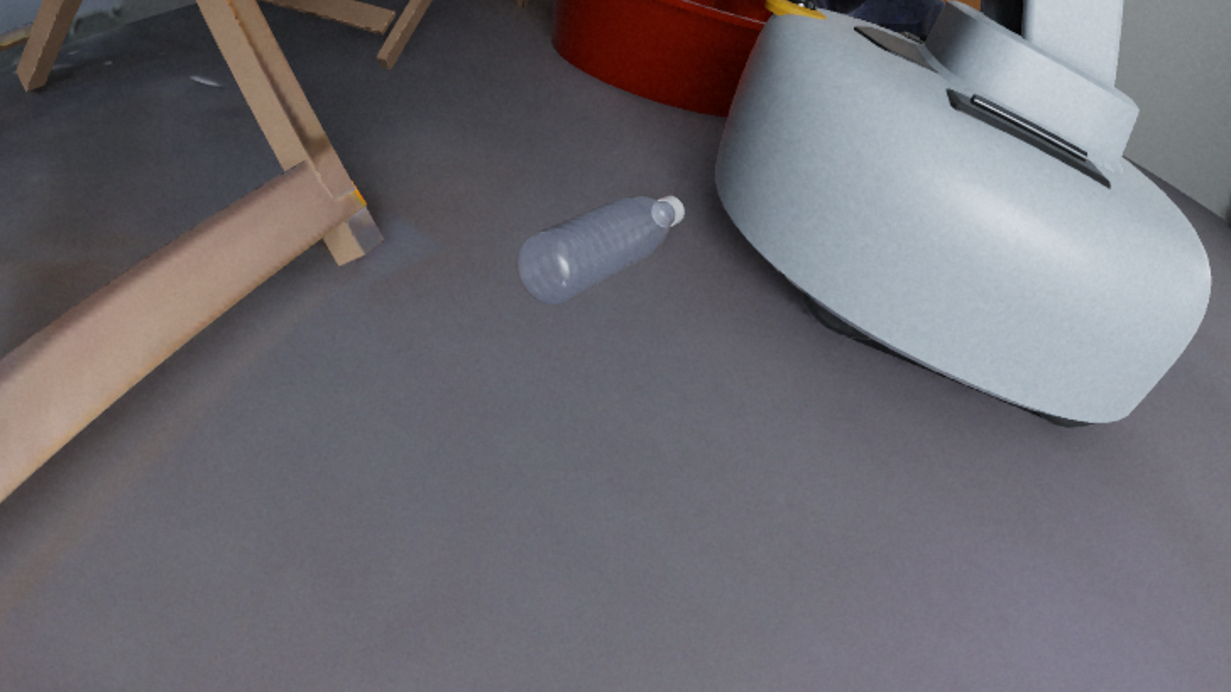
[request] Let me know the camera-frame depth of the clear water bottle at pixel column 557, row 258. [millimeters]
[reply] The depth is 568 mm.
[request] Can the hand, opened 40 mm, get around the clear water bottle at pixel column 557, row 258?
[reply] no
